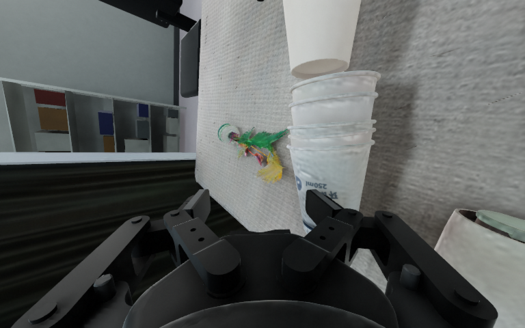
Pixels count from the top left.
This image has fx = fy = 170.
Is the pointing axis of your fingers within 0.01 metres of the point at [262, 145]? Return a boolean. false
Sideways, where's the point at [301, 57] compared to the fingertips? The side offset from the fingertips to the point at [301, 57] works out to 0.035 metres to the right.
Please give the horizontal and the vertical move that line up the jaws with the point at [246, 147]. Before approaching the point at [246, 147], the arm must first move 0.020 metres to the left and 0.020 metres up.
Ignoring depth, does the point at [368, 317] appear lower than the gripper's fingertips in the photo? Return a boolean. True.
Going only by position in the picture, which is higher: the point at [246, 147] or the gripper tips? The point at [246, 147] is higher in the picture.
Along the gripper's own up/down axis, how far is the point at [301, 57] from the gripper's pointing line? In the gripper's frame, the point at [301, 57] sits relative to its pointing line, up or down, at 0.115 metres up.
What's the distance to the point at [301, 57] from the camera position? From the look of it, the point at [301, 57] is 0.136 metres from the camera.
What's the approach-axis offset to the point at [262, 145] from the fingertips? The approach depth from the fingertips to the point at [262, 145] is about 0.121 metres.
